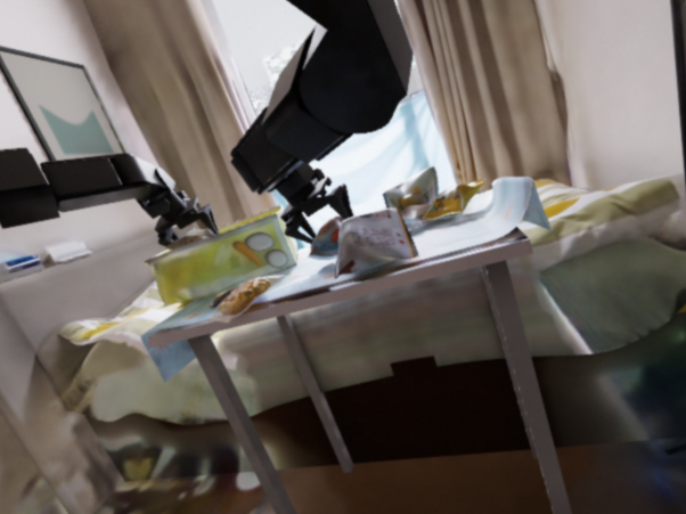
(1) i need the depth for the pale snack bag near (398, 200)
In cm, please. Answer in JSON.
Solution: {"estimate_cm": 71.6}
(2) distance from camera to the spot at (318, 48)? In cm, please. Answer in JSON.
Solution: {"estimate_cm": 30.2}
(3) Which of the two, the gold snack bag near (441, 206) or the waffle near (234, 309), is further from the camera? Answer in JSON.
Solution: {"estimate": "gold snack bag"}
(4) How far is it from the waffle near (234, 309) over to the gold snack bag near (441, 206)? In cm, please. Answer in JSON.
Solution: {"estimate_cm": 41.2}
